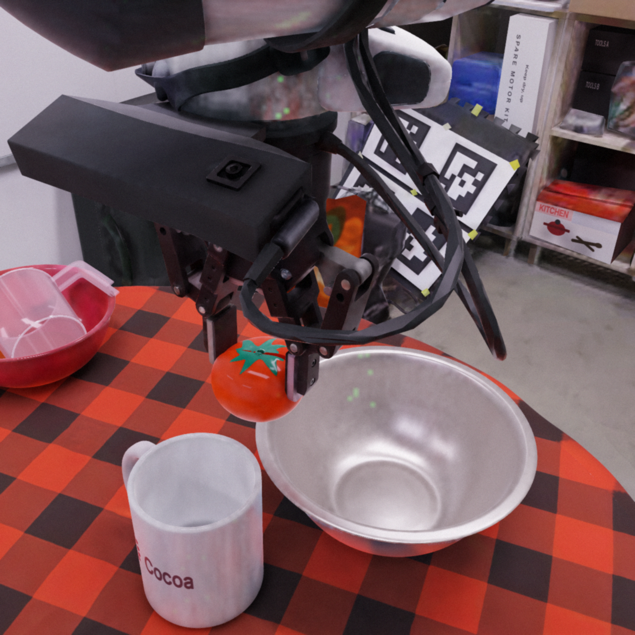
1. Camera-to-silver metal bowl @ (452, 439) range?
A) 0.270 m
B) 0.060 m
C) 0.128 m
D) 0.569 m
D) 0.569 m
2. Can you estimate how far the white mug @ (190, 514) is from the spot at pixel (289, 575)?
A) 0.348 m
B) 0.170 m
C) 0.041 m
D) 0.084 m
D) 0.084 m
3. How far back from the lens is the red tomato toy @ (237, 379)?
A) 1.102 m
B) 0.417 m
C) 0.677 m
B) 0.417 m
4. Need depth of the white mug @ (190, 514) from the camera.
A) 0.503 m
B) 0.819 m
A) 0.503 m
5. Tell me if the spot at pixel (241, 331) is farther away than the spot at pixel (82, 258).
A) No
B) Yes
A) No
